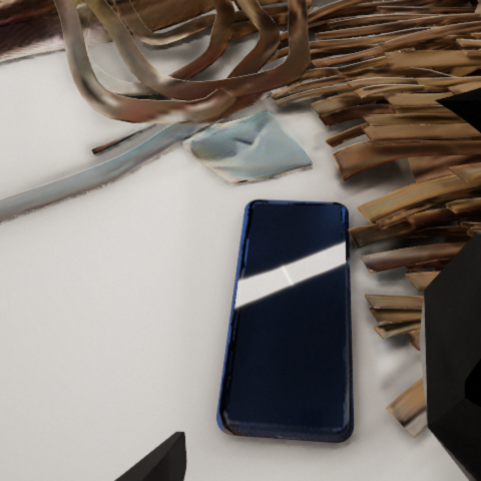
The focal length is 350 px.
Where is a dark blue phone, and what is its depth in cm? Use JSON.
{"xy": [302, 249], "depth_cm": 26.0}
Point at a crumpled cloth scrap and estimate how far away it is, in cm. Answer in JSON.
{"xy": [235, 143], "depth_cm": 32.1}
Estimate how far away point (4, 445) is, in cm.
21.6
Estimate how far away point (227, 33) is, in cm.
37.7
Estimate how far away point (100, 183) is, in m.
0.31
